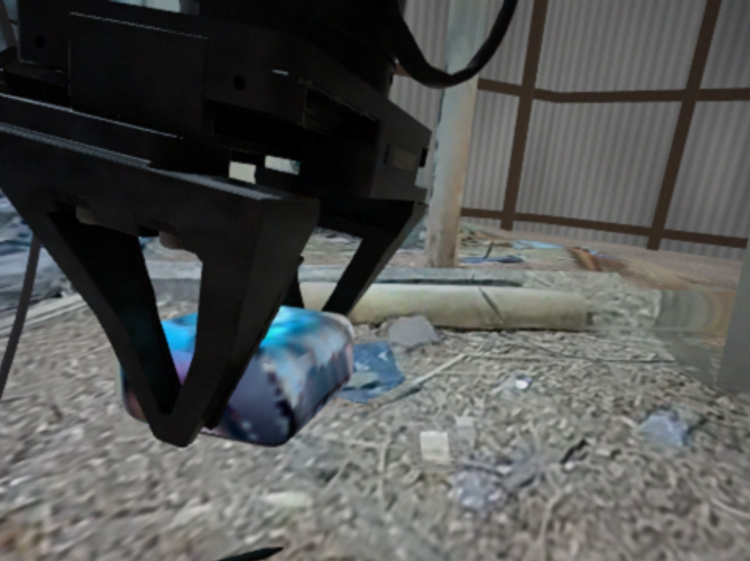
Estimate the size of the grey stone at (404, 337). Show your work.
Actual span ≈ 8.7 cm
Edges: (388, 342), (434, 329)
Span in pixels = √((434 − 388)² + (342 − 329)²) = 48 px
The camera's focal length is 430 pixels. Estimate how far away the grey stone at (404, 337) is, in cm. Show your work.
Distance from the camera = focal length × actual span / span in pixels = 430 × 8.7 / 48 = 77.9 cm
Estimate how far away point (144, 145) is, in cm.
7.5
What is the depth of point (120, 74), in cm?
8.0
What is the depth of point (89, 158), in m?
0.08
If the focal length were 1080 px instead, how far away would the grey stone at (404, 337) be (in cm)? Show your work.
Distance from the camera = focal length × actual span / span in pixels = 1080 × 8.7 / 48 = 195.8 cm
